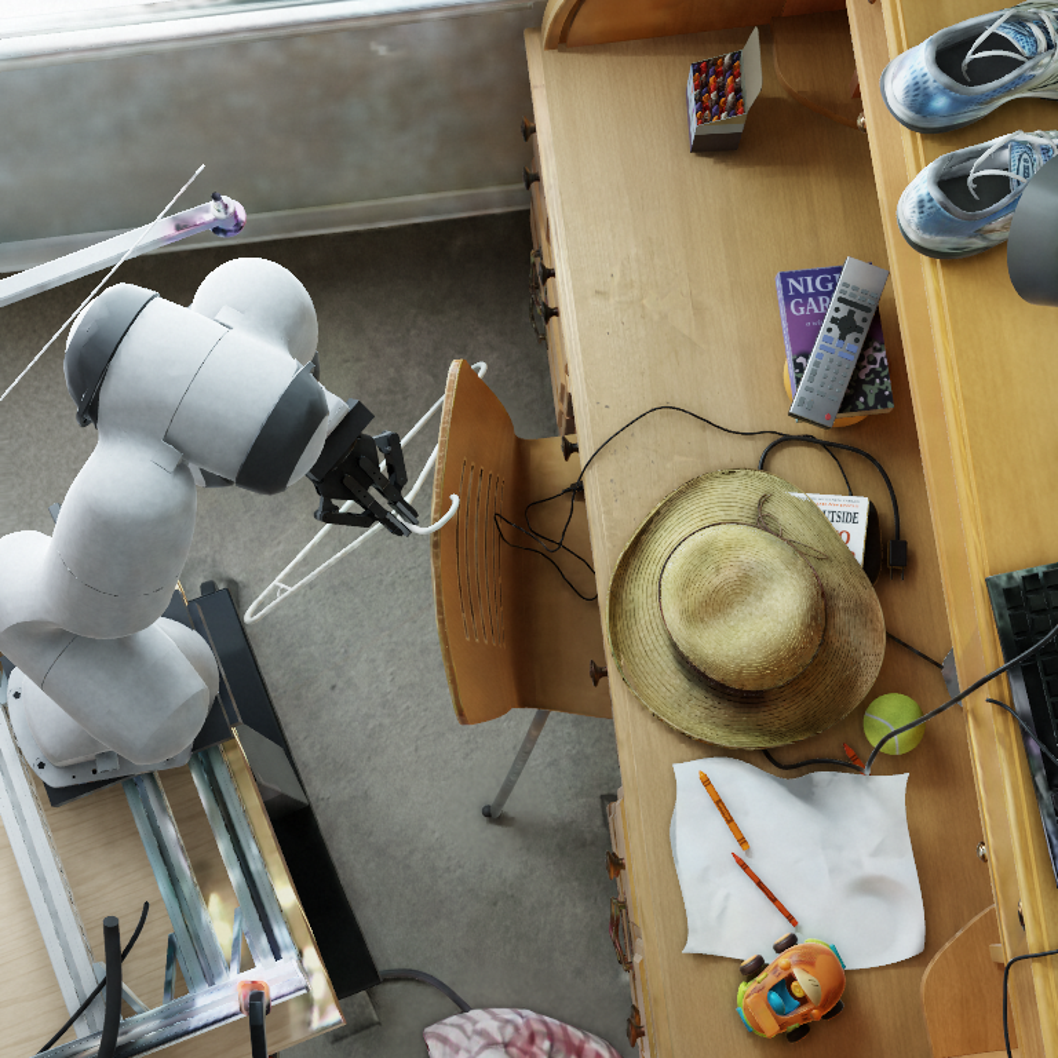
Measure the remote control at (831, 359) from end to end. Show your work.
True size ~ 19.2 cm
Edge pixels: (808, 423), (868, 263)
Size in pixels = sqrt((868 - 808)**2 + (423 - 263)**2) = 171 px
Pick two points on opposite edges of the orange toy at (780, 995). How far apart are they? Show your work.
True size ~ 12.3 cm
Edge pixels: (742, 1020), (840, 956)
Size in pixels = sqrt((840 - 742)**2 + (1020 - 956)**2) = 117 px
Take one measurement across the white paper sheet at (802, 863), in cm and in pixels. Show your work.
True size ~ 25.7 cm
Edge pixels: (673, 858), (915, 869)
Size in pixels = sqrt((915 - 673)**2 + (869 - 858)**2) = 242 px
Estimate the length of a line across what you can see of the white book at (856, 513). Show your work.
True size ~ 4.5 cm
Edge pixels: (836, 528), (869, 504)
Size in pixels = sqrt((869 - 836)**2 + (528 - 504)**2) = 41 px
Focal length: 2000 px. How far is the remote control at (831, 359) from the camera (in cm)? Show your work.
Distance = focal length * true size / size in pixels = 2000 * 19.2 / 171 = 224.6 cm
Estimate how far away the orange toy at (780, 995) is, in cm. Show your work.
Distance = focal length * true size / size in pixels = 2000 * 12.3 / 117 = 210.3 cm
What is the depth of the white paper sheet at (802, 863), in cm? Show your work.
Distance = focal length * true size / size in pixels = 2000 * 25.7 / 242 = 212.4 cm
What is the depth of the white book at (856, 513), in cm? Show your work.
Distance = focal length * true size / size in pixels = 2000 * 4.5 / 41 = 219.5 cm
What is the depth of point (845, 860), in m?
2.148
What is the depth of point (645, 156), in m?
2.301
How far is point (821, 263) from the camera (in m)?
2.280
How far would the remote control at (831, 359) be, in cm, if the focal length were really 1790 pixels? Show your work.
Distance = focal length * true size / size in pixels = 1790 * 19.2 / 171 = 201.0 cm
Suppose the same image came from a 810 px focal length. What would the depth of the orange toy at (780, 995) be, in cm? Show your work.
Distance = focal length * true size / size in pixels = 810 * 12.3 / 117 = 85.2 cm
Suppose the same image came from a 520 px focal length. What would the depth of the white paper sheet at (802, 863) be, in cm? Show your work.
Distance = focal length * true size / size in pixels = 520 * 25.7 / 242 = 55.2 cm
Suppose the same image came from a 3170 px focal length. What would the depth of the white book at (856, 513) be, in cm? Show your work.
Distance = focal length * true size / size in pixels = 3170 * 4.5 / 41 = 347.9 cm
